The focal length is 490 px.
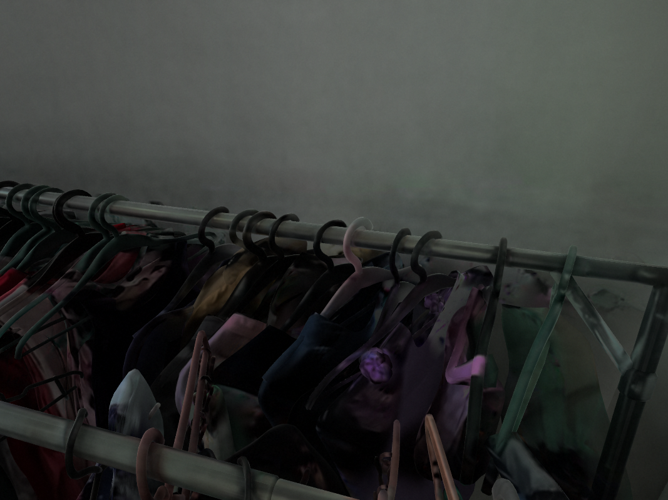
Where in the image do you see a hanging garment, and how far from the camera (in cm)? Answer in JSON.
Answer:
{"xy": [145, 302], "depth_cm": 76.8}

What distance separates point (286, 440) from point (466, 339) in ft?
0.978

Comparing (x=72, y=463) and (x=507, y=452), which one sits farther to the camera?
(x=507, y=452)

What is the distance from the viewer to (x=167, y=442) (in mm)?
624

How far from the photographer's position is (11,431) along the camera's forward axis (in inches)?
13.92

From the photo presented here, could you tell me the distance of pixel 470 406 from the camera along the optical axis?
1.679 ft

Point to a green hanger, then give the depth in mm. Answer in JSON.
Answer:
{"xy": [542, 338], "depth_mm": 552}

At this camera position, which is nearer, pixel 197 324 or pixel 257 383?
pixel 257 383

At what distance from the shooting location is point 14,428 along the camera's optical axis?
0.353 meters

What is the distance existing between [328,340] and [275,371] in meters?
0.079

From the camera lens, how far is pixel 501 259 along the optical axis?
1.807 ft

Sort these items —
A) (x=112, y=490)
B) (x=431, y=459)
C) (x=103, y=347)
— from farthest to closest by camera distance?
(x=103, y=347) > (x=431, y=459) > (x=112, y=490)

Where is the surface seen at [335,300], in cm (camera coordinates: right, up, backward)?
(0.2, -6.4, -61.6)

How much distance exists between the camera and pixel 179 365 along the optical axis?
0.603 meters

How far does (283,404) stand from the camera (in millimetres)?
586

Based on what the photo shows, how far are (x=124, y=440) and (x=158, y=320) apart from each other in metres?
0.276

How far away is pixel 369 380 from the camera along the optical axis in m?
0.568

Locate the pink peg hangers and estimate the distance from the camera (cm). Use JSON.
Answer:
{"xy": [216, 429], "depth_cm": 55.6}

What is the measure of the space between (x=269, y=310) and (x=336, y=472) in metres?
0.230

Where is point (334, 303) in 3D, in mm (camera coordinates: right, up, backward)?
(0, -68, -615)
